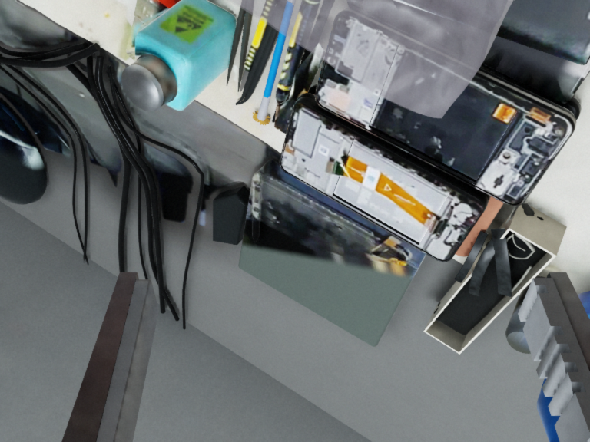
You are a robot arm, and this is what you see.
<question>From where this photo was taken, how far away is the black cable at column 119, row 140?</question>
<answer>60.8 centimeters</answer>
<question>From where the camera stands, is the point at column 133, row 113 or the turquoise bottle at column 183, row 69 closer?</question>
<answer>The turquoise bottle at column 183, row 69</answer>
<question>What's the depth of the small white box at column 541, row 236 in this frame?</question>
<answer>42.0 centimeters</answer>
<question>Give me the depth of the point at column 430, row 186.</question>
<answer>42.1 centimeters</answer>
